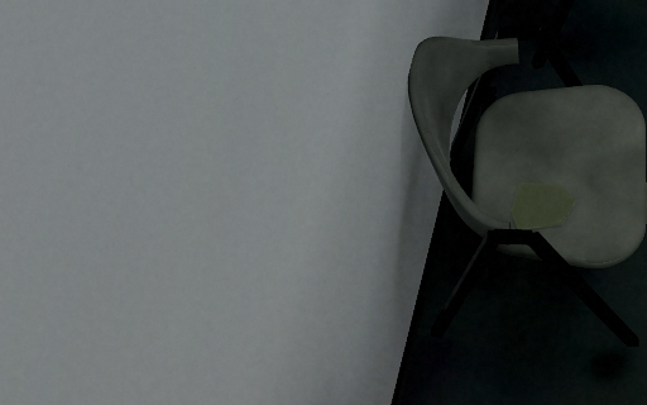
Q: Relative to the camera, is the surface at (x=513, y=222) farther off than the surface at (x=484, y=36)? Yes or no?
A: No
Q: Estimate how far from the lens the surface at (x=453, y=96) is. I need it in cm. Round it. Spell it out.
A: Two hundred seventy-five centimetres
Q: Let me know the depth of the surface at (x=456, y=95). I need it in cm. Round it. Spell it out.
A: Two hundred seventy-seven centimetres
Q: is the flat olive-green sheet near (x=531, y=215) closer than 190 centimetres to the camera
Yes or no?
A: No
